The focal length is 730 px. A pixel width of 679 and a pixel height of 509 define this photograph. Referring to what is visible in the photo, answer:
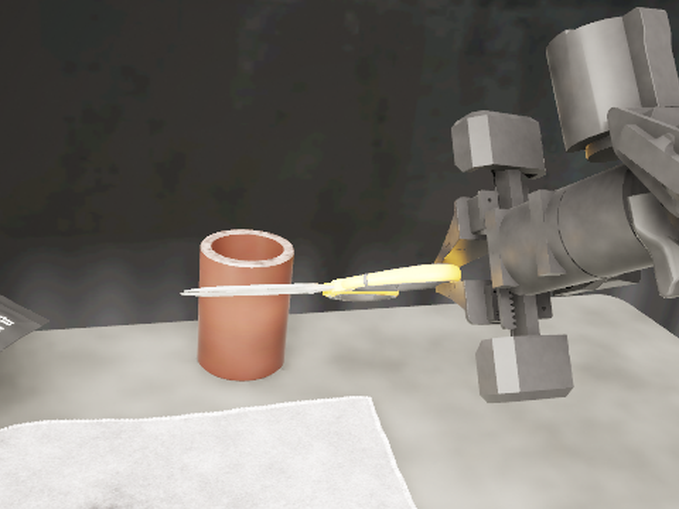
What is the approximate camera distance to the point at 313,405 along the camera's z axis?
2.036 feet

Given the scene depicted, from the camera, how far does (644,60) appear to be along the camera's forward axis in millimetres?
360

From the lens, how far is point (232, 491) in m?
0.515

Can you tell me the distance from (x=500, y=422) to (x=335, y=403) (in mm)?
144

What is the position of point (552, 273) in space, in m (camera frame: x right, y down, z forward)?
(0.119, 0.011, 0.404)

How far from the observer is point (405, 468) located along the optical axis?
56.0 cm

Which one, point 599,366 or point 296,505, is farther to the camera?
point 599,366

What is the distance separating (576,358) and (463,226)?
342mm

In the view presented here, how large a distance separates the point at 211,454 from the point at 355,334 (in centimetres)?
24.0

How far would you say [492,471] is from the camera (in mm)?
566

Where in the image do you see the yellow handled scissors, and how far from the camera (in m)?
[444,273], 0.511 m

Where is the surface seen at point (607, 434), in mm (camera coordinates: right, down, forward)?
(234, 157, 627)

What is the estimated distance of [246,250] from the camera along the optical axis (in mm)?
674

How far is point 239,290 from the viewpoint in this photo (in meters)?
0.504

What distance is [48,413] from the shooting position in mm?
581

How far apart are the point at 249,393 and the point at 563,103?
374 millimetres

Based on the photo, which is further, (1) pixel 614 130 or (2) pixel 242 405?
(2) pixel 242 405

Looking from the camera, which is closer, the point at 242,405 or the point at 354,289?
the point at 354,289
